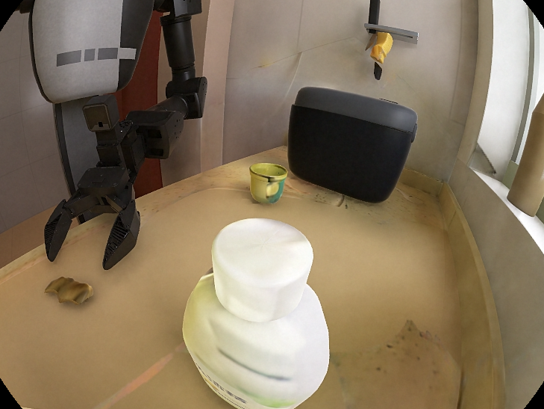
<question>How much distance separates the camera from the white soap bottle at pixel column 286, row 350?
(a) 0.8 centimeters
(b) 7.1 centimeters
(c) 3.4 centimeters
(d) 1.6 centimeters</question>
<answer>b</answer>
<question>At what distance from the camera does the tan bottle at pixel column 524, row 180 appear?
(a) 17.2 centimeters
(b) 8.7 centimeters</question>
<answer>a</answer>
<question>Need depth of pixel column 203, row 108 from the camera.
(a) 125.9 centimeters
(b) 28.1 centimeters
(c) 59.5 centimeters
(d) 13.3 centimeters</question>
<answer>c</answer>
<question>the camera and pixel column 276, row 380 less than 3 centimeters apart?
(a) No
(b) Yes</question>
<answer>a</answer>
